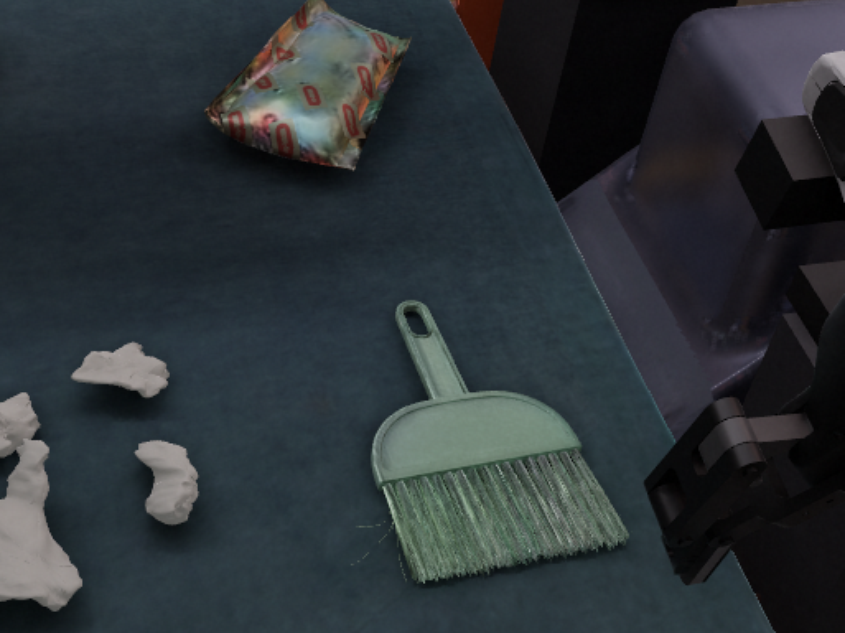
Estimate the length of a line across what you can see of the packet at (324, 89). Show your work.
Physical size ~ 9.2 cm
Opposite edges: (258, 53), (376, 117)
Apparent size = sqrt((376 - 258)**2 + (117 - 53)**2) = 134 px
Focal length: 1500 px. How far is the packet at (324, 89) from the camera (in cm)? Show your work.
Depth = focal length * physical size / apparent size = 1500 * 9.2 / 134 = 103.0 cm
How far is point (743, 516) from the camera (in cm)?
51.4
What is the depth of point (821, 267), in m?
0.93
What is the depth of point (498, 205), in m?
0.98
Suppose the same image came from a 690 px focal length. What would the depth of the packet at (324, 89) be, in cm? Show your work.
Depth = focal length * physical size / apparent size = 690 * 9.2 / 134 = 47.4 cm
